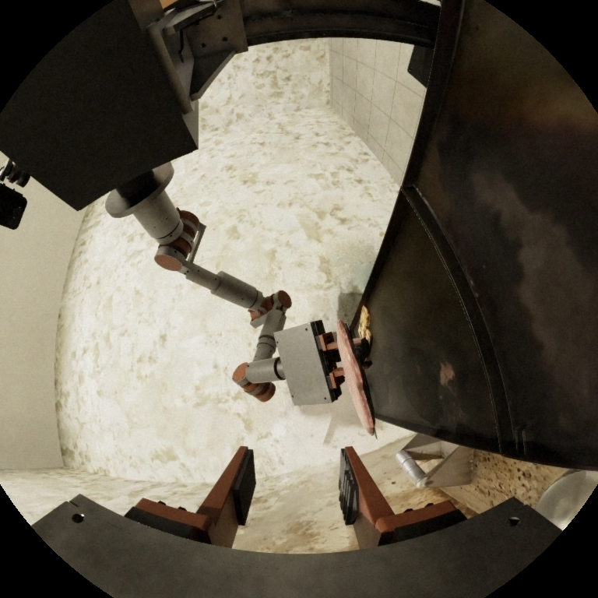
Distance, the meat patty near (346, 350) to point (425, 161), in centimeters? Round it. Answer in JSON. -> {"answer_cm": 20}
Quick one: depth of the meat patty near (346, 350), in centimeters? Round it. Answer in JSON. -> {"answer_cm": 20}
Check the photo: how much farther is point (425, 161) than point (375, 495), in centimeters? Round it. Answer in JSON. -> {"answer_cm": 12}
Can you measure point (143, 328) to point (141, 314), in centimeters? Round it. Answer in JSON. -> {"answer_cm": 10}
